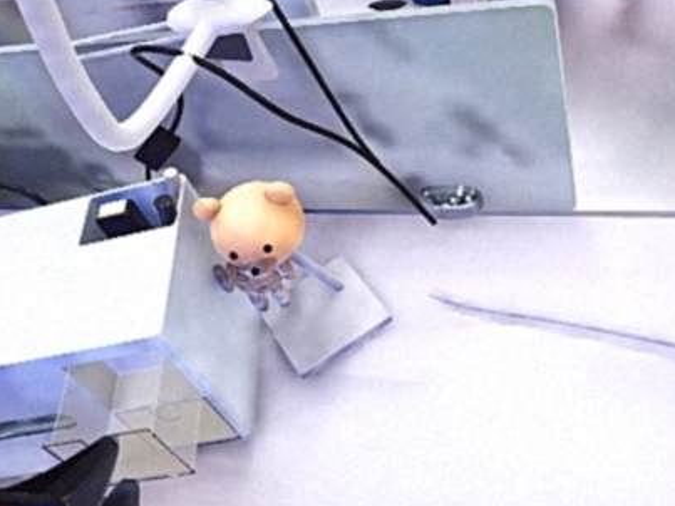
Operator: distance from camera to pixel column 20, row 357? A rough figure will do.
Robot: 42 cm
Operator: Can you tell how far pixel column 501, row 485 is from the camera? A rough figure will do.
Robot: 42 cm
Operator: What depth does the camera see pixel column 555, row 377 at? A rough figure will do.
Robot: 45 cm
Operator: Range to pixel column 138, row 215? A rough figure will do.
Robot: 48 cm
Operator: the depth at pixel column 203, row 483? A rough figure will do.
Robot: 48 cm
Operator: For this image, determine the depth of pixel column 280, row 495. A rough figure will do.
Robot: 45 cm
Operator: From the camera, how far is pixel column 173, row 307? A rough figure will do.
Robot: 42 cm
